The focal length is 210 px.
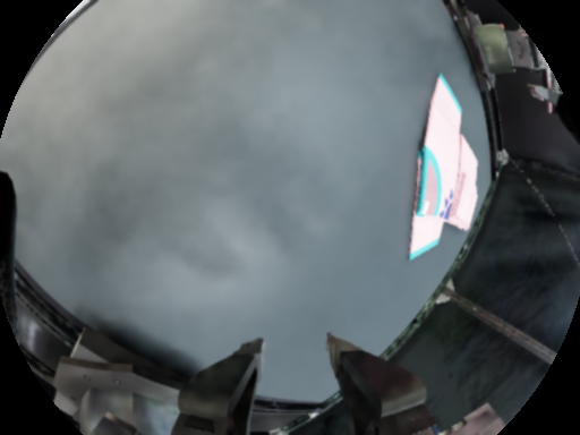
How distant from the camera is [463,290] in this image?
14.30 inches

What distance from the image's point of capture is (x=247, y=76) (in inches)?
5.02

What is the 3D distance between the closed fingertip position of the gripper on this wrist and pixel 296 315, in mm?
94

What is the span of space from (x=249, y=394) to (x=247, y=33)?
0.796ft

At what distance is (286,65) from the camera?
0.135 m

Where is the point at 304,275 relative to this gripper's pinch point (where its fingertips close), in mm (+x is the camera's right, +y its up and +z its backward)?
(11, 25, -77)

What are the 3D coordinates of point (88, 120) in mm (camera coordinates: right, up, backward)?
(-145, 70, -86)

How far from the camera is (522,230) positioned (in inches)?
12.14

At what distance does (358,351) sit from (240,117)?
16.9cm

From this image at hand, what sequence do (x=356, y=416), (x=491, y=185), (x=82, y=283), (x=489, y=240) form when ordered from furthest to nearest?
(x=491, y=185)
(x=489, y=240)
(x=82, y=283)
(x=356, y=416)

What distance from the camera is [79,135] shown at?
3.37 inches

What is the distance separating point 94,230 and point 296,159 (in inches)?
6.89

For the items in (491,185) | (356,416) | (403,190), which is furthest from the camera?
(491,185)

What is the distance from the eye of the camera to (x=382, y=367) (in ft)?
0.224

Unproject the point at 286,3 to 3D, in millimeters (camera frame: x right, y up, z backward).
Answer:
(-4, 190, -114)

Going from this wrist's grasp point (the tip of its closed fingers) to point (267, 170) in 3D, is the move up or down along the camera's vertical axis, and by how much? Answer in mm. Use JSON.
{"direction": "up", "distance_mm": 120}

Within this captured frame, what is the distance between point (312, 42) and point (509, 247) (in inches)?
25.16

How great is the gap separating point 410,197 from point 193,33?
0.969 feet

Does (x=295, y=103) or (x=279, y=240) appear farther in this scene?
(x=279, y=240)

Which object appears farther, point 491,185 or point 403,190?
point 491,185

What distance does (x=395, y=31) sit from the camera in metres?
0.163

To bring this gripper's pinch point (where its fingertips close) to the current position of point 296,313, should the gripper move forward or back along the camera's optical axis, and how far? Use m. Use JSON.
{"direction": "forward", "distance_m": 0.089}

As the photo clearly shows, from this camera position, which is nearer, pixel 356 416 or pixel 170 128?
pixel 356 416

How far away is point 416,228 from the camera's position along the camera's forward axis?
260 millimetres

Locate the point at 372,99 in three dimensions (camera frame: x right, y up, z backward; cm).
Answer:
(8.4, 12.1, -17.6)

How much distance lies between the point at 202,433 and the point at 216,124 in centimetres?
16.9

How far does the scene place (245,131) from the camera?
141mm
